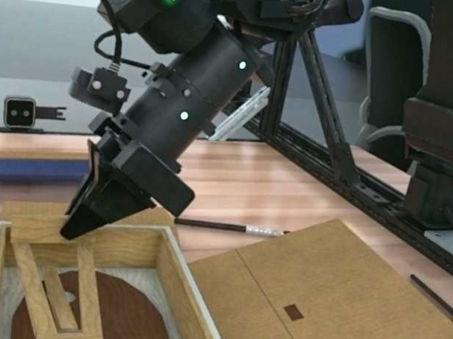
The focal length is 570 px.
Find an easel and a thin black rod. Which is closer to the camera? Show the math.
Easel: at (27, 226), depth: about 44.8 cm
Thin black rod: at (202, 222), depth: about 63.1 cm
Compare the depths: 44.8 < 63.1
Closer to the camera: easel
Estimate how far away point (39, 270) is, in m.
0.50
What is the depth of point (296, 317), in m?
0.49
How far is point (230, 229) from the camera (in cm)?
63.2
